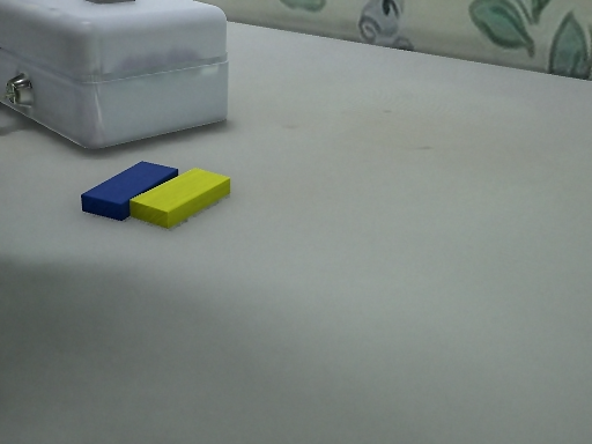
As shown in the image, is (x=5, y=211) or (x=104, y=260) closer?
(x=104, y=260)

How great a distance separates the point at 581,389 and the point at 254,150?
0.202 m

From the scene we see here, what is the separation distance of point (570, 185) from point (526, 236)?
6.9 centimetres

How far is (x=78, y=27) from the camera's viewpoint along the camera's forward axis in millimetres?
308

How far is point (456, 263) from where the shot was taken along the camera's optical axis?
255mm

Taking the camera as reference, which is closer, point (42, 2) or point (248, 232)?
point (248, 232)

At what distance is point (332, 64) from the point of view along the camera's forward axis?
526 mm

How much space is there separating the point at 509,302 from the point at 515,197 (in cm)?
9.4

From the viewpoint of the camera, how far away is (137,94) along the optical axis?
33.6cm

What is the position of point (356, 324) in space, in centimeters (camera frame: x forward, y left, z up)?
(21.6, -1.9, -3.2)

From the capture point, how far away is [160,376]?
18.8 cm

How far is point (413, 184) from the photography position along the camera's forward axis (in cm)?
32.1

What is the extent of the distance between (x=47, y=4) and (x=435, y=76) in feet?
0.919

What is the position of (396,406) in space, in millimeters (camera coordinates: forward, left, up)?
(182, -26, -48)

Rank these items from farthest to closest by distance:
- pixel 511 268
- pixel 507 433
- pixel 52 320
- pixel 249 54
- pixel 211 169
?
pixel 249 54, pixel 211 169, pixel 511 268, pixel 52 320, pixel 507 433

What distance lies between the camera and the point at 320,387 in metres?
0.187

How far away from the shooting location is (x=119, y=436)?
16.7 cm

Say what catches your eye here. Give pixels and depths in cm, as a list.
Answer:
- yellow domino (194, 190): 28.2 cm
- blue domino (138, 177): 29.0 cm
